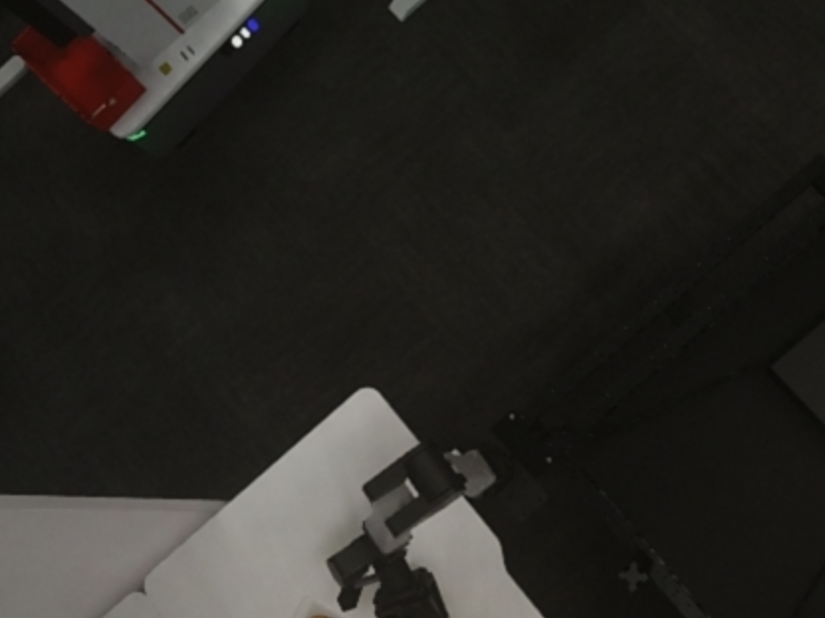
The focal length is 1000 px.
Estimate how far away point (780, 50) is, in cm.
264.3
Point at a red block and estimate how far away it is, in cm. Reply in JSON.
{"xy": [100, 92], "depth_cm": 270.3}
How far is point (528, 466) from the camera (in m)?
1.816
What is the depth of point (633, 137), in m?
2.682
